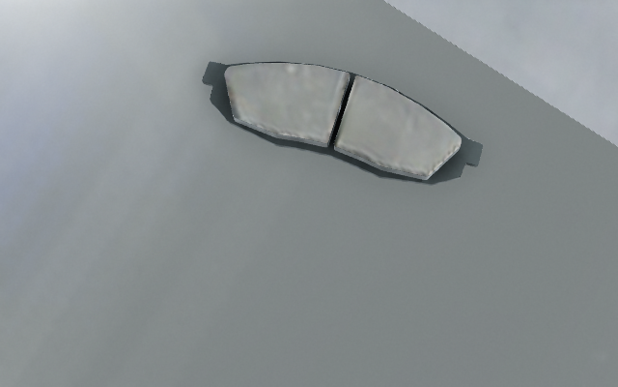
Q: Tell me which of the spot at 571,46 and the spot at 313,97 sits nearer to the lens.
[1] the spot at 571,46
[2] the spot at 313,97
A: 2
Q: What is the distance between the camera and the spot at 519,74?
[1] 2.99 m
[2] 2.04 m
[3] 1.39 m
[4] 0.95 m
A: 3
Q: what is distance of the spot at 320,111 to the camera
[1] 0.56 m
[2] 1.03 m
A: 1
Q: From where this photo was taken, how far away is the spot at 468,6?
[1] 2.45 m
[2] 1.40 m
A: 2
